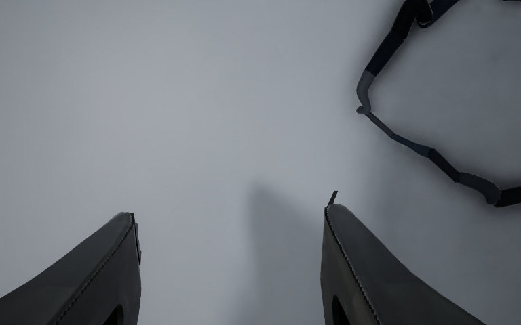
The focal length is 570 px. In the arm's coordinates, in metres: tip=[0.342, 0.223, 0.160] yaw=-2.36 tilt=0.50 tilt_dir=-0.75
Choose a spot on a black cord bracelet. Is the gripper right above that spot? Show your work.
Black cord bracelet: pixel (502, 197)
Where the gripper would land: (247, 180)
Offset right in the picture: about 0.087 m
Offset up in the picture: about -0.005 m
Picture right, in the arm's axes = (cos(yaw), sin(yaw)) = (cos(-2.36), sin(-2.36)) = (-0.710, -0.704)
Picture up, in the arm's axes = (-sin(yaw), cos(yaw)) = (0.704, -0.710)
Move = offset right * picture right + offset up * picture up = 0.087 * (-0.710, -0.704) + (-0.005) * (0.704, -0.710) = (-0.065, -0.058) m
Target = tip + move = (0.342, 0.223) + (-0.065, -0.058) = (0.277, 0.165) m
Distance to move = sqrt((-0.065)^2 + (-0.058)^2) = 0.087 m
Lined up (within 0.02 m)? 0.087 >= 0.02, so no
